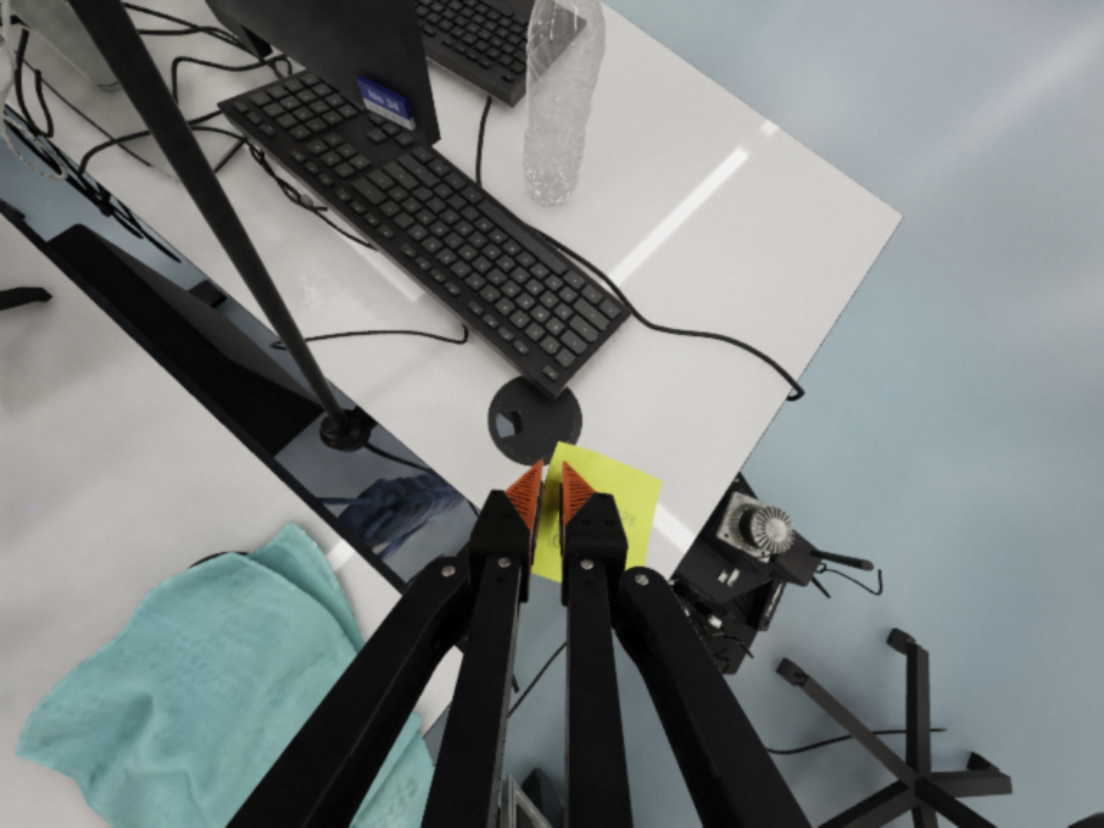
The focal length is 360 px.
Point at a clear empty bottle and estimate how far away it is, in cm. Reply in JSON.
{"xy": [559, 39], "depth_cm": 25.9}
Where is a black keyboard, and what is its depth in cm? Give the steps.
Position in the image: (444, 242)
Opposite edges: (274, 82), (593, 357)
Apparent size = sqrt((593 - 274)^2 + (357 - 82)^2) = 421 px
Physical size: about 43.6 cm
Distance from the camera = focal length * physical size / apparent size = 360 * 43.6 / 421 = 37.3 cm
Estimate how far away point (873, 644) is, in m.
1.099
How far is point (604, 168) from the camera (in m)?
0.432
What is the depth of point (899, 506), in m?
1.212
